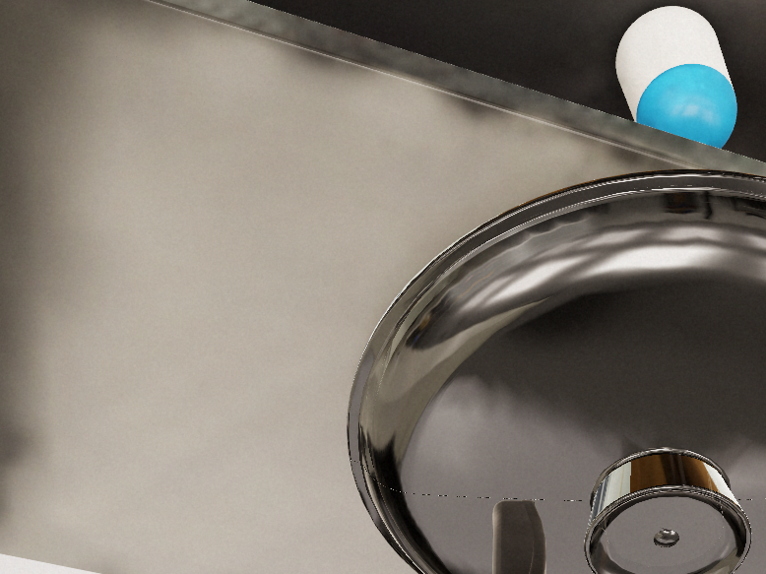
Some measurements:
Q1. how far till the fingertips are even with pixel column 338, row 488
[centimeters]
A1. I'd say 4 cm.

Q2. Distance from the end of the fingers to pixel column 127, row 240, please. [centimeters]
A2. About 11 cm from pixel column 127, row 240.

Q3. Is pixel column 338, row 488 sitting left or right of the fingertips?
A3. Left.

